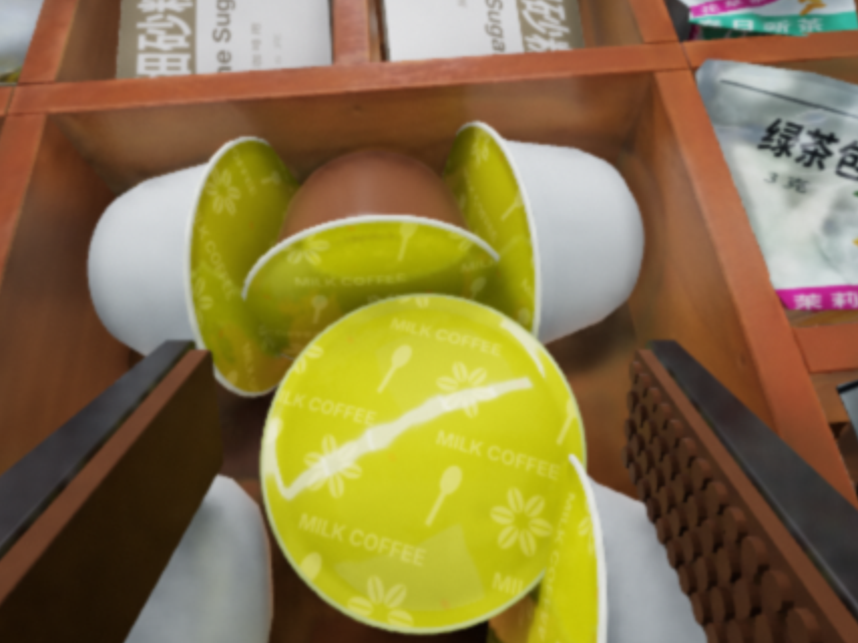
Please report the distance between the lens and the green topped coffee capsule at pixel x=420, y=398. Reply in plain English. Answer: 0.103 meters or so.
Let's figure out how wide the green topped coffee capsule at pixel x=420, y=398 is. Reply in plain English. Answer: Best guess: 0.050 meters.
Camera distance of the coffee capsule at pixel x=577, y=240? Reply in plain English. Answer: Looks like 0.114 meters.
